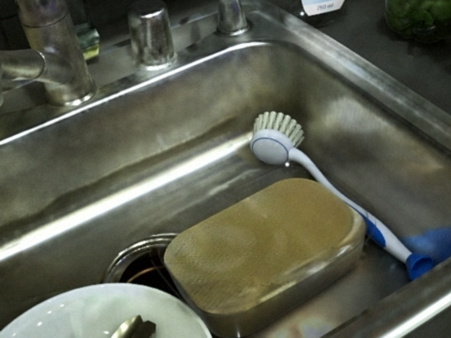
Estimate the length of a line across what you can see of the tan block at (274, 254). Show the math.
Physical size ≈ 13.7 cm
Edge pixels: (231, 184), (303, 300)
Size in pixels = √((303 − 231)² + (300 − 184)²) = 137 px
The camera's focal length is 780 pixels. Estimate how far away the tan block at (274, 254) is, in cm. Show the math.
Depth = focal length × physical size / size in pixels = 780 × 13.7 / 137 = 78.0 cm
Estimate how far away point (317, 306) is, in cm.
71.4
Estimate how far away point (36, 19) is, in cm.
73.8
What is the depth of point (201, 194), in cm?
85.6
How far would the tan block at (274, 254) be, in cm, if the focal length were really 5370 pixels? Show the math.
Depth = focal length × physical size / size in pixels = 5370 × 13.7 / 137 = 537.0 cm
